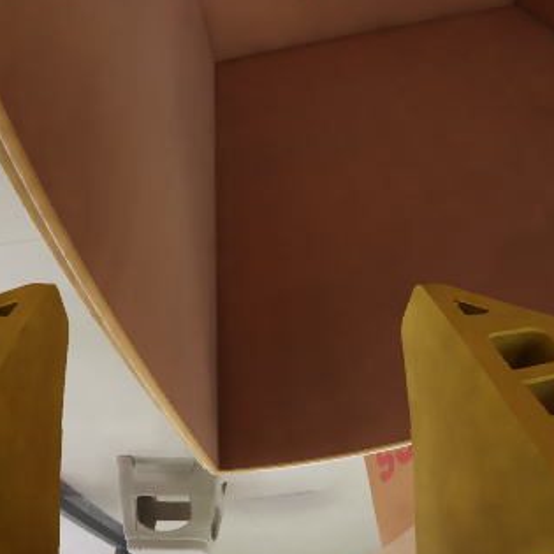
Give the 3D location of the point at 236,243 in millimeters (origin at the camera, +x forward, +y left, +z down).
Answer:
(388, 30, -25)

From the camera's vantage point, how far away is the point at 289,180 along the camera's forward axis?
428 millimetres

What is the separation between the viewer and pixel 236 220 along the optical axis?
405 mm

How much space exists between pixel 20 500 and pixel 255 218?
346 mm

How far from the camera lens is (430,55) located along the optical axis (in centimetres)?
53.1

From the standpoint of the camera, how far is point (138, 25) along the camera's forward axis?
247 millimetres

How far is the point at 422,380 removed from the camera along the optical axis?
93 millimetres

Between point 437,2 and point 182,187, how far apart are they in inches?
19.08

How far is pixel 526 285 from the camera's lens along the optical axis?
1.028 feet

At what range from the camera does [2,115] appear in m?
0.108

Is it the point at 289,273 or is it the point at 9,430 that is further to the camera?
the point at 289,273

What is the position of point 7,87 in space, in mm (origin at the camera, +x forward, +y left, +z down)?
(109, 67, -44)

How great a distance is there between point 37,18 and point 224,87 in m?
0.457

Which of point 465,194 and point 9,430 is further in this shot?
point 465,194

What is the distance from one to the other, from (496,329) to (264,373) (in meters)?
0.241

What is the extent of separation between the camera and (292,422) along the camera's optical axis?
0.286m
